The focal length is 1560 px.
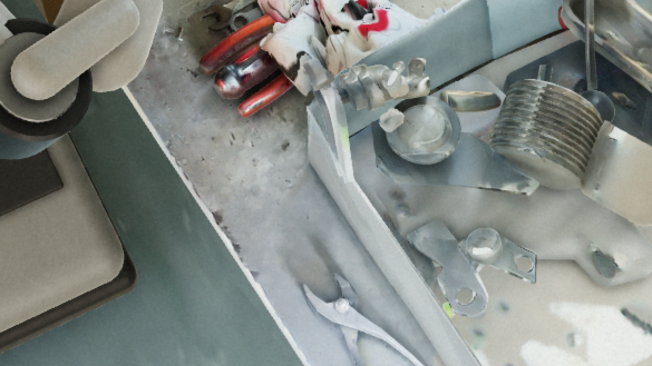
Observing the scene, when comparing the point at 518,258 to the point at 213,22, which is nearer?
the point at 518,258

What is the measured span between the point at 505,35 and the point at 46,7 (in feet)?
3.83

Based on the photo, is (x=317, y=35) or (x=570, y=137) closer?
(x=570, y=137)

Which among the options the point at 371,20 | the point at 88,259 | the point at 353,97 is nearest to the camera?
the point at 353,97

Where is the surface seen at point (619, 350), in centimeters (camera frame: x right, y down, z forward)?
(26.1, 15.0, 138.9)

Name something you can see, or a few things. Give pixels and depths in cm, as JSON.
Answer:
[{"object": "silver pliers", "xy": [347, 305], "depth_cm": 137.8}, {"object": "open ended spanner", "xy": [226, 10], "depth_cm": 147.5}]

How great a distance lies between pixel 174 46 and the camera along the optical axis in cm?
146.6

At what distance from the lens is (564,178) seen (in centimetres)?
134.0

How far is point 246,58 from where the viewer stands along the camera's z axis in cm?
143.1

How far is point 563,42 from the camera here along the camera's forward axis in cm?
148.1

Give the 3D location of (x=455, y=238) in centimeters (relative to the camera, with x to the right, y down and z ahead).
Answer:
(11.3, 4.9, 135.9)

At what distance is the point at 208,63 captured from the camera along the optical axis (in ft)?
4.74

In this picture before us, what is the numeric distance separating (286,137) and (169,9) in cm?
17.0

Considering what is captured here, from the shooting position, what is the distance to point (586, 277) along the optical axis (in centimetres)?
140.9

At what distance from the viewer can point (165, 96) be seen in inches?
57.07

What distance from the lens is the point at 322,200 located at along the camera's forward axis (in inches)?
56.08

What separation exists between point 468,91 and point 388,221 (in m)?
0.13

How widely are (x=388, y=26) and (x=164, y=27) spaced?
21.9 cm
